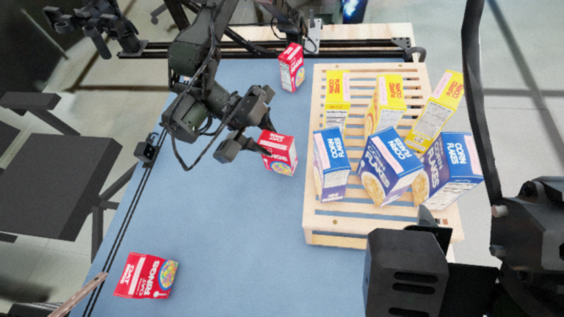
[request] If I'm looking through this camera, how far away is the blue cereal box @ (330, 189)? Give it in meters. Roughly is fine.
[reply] 0.39m
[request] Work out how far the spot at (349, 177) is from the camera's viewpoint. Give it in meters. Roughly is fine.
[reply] 0.46m
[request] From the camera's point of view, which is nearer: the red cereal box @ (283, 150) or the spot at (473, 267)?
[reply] The spot at (473, 267)
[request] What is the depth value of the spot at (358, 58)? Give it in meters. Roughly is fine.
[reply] 0.84m
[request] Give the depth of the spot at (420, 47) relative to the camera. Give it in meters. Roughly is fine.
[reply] 0.77m
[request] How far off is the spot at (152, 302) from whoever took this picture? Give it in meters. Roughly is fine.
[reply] 0.55m
